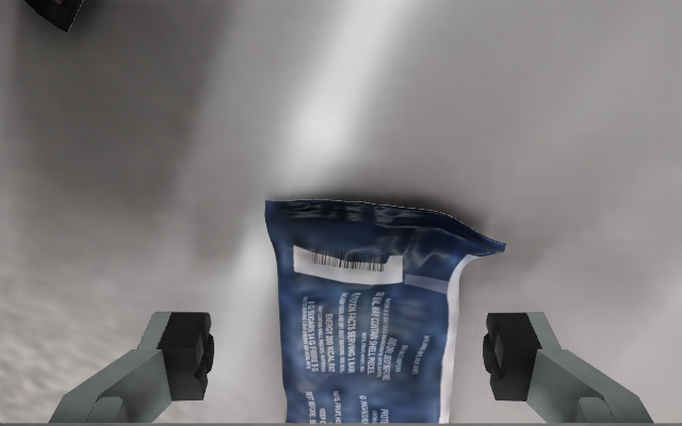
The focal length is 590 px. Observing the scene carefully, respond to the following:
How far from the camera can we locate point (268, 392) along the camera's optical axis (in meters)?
0.212

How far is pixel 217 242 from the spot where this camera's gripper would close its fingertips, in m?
0.049

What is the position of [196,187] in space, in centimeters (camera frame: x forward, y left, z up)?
(17.4, 4.2, 0.7)

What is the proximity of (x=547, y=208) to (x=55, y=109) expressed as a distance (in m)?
0.142

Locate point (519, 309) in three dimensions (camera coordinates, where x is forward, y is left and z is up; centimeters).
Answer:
(19.2, -5.8, -3.1)

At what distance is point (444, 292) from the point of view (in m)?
0.173

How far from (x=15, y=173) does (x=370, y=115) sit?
105 millimetres

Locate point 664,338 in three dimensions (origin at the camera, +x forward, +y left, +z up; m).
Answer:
(0.197, -0.107, -0.041)

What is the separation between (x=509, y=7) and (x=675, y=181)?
7.1cm

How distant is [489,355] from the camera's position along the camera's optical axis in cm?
16.2

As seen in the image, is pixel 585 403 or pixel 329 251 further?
pixel 329 251

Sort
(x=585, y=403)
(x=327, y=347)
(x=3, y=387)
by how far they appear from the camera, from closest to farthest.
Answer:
(x=585, y=403)
(x=327, y=347)
(x=3, y=387)

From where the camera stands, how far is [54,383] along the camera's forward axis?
0.697 ft

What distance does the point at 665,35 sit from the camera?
0.496 feet

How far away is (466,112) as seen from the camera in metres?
0.162

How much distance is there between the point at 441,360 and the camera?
7.27 inches

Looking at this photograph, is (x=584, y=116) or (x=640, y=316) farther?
(x=640, y=316)

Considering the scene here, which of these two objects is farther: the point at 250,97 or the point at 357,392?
the point at 357,392

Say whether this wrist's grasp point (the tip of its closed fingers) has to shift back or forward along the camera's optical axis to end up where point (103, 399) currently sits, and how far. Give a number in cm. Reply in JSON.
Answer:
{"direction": "back", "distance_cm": 3.8}

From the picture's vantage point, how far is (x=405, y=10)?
0.491 feet

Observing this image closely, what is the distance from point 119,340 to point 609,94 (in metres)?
0.171

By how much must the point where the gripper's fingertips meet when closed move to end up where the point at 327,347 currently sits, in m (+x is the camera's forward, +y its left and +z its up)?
(0.017, 0.006, -0.009)

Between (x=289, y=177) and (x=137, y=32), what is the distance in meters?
0.055

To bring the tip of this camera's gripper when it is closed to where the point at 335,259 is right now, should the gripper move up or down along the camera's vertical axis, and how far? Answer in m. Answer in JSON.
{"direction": "up", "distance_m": 0.019}

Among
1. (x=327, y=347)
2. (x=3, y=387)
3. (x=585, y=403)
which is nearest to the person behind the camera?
(x=585, y=403)

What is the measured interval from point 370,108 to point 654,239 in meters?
0.096

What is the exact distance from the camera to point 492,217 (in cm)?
17.7
